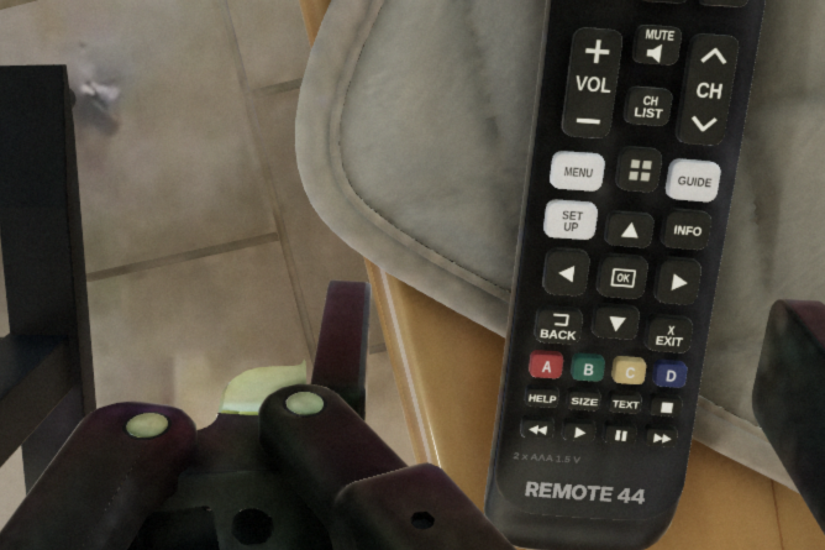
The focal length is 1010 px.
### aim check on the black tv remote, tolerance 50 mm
yep

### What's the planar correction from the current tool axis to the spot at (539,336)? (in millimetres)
right by 3 mm; down by 21 mm

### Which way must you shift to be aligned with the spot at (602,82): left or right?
right

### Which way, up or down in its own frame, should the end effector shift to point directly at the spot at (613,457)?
down

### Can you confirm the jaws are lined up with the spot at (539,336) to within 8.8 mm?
nope

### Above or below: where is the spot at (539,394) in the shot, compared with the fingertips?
below

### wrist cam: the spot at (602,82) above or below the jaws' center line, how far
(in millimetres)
up by 30 mm

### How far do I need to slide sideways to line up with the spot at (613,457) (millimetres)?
right by 21 mm

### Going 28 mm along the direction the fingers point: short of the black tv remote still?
yep

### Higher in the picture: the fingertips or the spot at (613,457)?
the fingertips

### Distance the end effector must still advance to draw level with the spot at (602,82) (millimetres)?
45 mm

